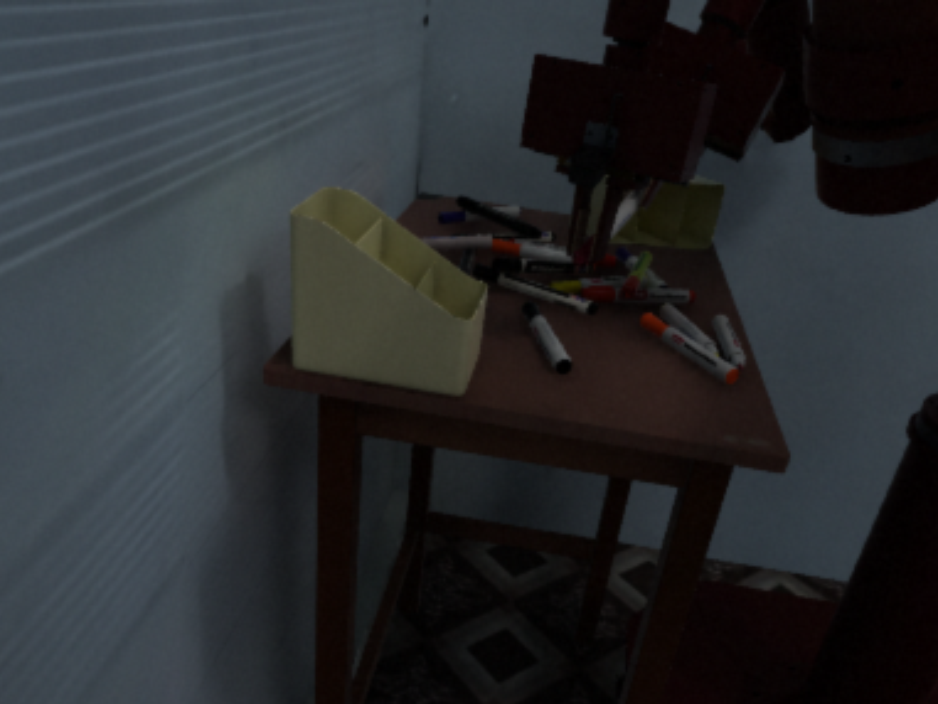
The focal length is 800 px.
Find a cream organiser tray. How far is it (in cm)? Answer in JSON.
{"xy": [380, 284], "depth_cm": 60.9}
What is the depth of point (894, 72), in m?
0.362
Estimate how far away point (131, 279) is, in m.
0.522
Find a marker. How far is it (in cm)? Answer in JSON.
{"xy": [732, 375], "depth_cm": 72.1}
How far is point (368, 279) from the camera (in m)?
0.608
